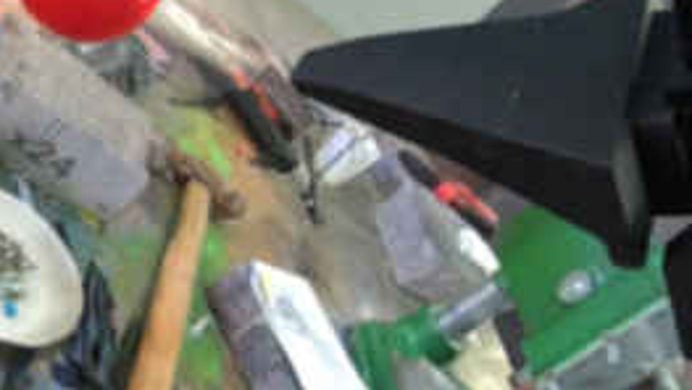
### Report the depth value at the rectangular block near 232,309. Round it.
0.71 m

### Which of these is closer to the viewer: the small rectangular box near 298,306 or the small grey carton near 74,154?
the small grey carton

### Tell me the distance from the viewpoint to the white bowl near 40,243. Round it.
0.58 m

### How far is point 419,138 from where the picture was taken? Round it.
0.18 m

### Distance of point 661,188 from the lens? Round it.
0.18 m

